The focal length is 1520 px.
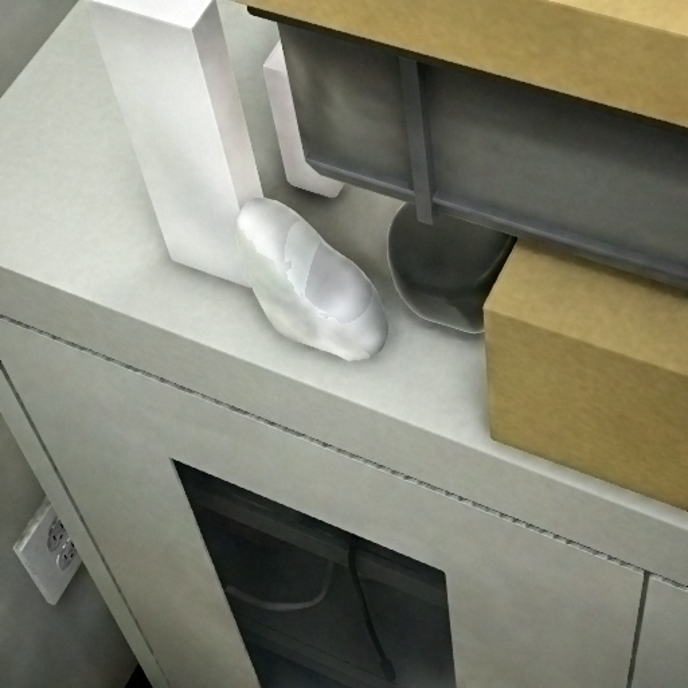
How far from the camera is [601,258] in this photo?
64.2cm

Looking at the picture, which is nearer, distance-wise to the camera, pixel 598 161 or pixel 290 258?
pixel 598 161

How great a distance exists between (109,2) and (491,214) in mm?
189

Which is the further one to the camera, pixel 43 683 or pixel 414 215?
pixel 43 683

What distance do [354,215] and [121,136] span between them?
0.151m

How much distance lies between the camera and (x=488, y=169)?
0.628 m

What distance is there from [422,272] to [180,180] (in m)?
0.127

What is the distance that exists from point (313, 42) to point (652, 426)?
221 millimetres

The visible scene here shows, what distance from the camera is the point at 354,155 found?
664mm

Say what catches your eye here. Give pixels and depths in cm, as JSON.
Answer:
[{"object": "grey storage bin", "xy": [438, 110], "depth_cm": 61.2}]

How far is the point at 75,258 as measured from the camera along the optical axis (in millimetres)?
832

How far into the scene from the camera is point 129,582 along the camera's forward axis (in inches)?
47.39

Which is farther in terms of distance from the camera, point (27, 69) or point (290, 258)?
point (27, 69)

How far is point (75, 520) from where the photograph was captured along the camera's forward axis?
1140mm

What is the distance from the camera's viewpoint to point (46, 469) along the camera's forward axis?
1.077 meters

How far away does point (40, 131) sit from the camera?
34.93 inches

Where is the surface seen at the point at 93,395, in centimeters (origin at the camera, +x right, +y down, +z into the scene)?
(-15.2, 3.1, 92.2)

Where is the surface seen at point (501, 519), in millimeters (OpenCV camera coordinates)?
(82, 91, 792)
